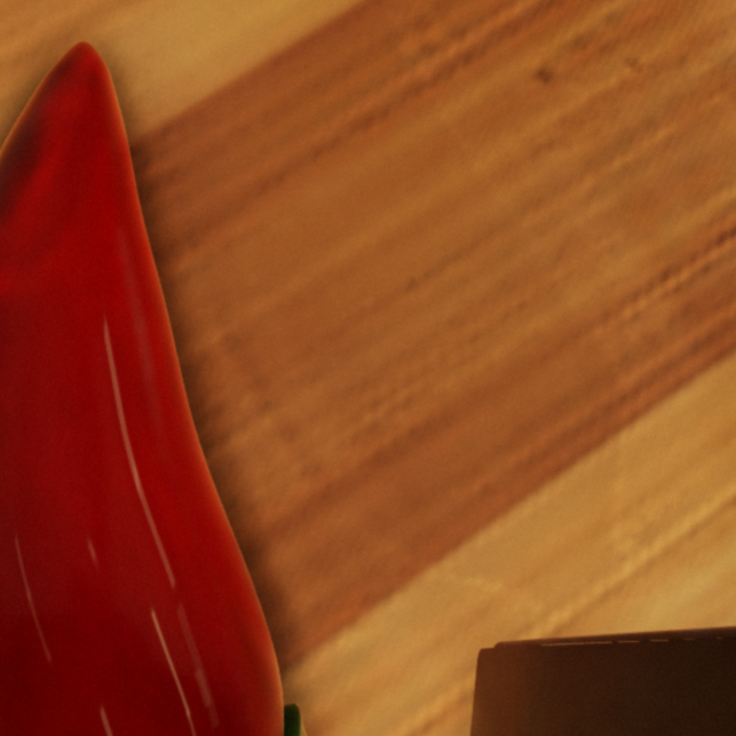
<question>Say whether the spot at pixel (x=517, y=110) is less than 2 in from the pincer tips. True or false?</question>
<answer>false</answer>
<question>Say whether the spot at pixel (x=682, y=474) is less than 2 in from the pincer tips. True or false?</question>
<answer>false</answer>
